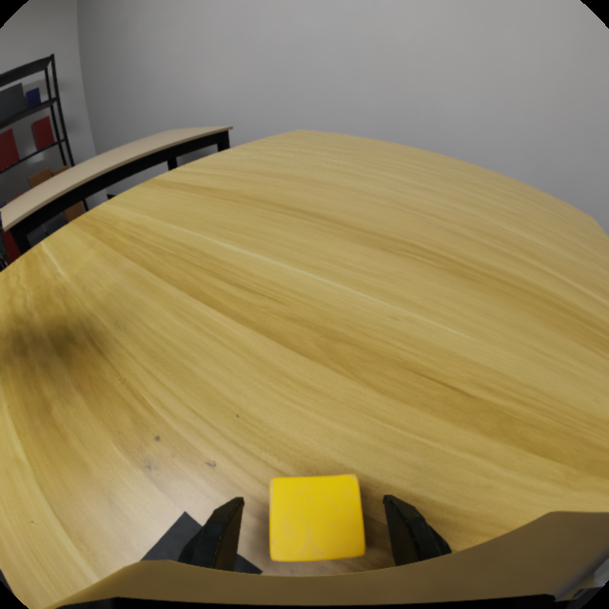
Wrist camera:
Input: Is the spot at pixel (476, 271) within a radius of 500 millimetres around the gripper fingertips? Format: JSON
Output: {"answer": true}
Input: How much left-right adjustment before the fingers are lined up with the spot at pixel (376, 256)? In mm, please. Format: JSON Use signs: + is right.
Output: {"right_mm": 76}
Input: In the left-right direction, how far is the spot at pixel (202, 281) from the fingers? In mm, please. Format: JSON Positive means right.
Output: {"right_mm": -109}
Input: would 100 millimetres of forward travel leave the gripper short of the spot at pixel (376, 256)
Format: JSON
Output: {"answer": true}
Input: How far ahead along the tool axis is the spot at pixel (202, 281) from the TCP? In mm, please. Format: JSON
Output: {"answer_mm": 176}
